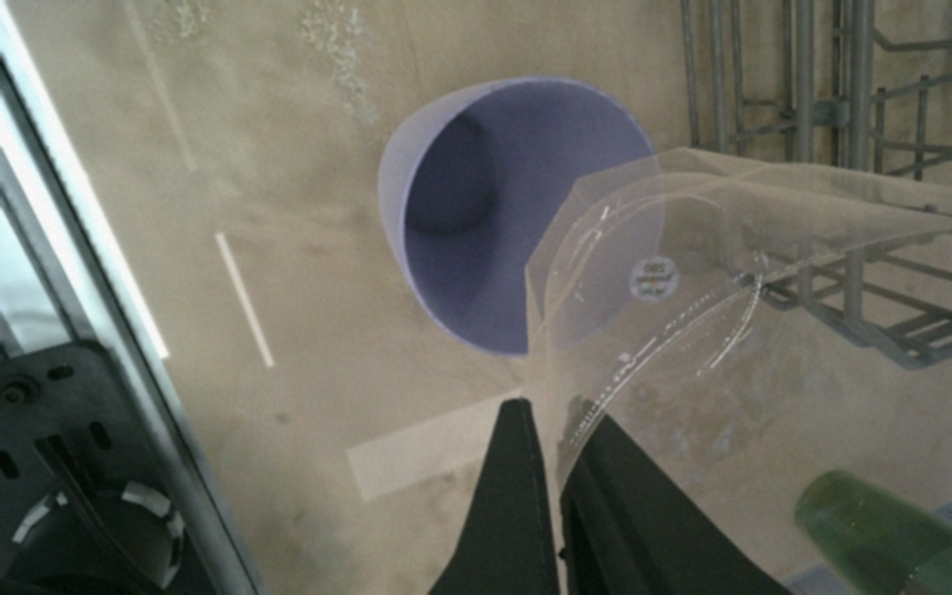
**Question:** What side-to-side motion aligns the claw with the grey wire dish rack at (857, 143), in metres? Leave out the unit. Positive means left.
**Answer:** -0.098

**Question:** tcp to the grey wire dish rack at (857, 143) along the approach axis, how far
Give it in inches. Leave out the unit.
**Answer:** 4.1

